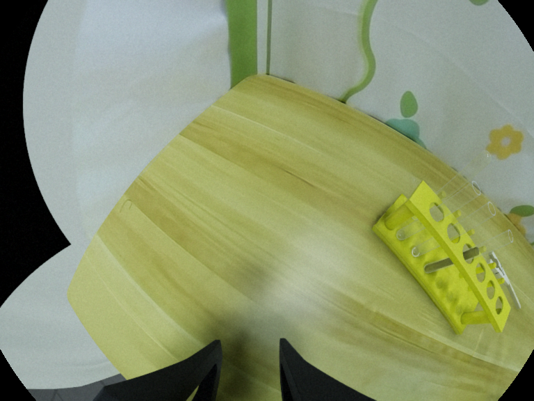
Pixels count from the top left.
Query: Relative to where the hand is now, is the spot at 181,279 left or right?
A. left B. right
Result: A
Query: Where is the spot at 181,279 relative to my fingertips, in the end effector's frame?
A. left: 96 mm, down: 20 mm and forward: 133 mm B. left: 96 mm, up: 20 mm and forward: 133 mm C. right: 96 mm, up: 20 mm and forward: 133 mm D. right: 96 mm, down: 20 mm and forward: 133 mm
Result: A
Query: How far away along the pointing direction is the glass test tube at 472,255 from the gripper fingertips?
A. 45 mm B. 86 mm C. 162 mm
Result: A
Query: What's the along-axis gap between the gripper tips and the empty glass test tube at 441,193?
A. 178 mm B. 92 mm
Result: B
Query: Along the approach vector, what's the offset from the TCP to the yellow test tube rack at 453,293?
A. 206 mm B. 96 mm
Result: B
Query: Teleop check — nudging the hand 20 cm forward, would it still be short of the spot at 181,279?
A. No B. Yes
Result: A
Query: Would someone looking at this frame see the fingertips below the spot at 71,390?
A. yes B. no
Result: B
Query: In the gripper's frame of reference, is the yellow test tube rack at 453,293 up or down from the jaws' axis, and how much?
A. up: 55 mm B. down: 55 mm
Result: B
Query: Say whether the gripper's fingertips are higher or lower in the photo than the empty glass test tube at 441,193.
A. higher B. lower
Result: B
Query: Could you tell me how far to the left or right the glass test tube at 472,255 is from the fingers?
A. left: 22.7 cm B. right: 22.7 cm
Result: B
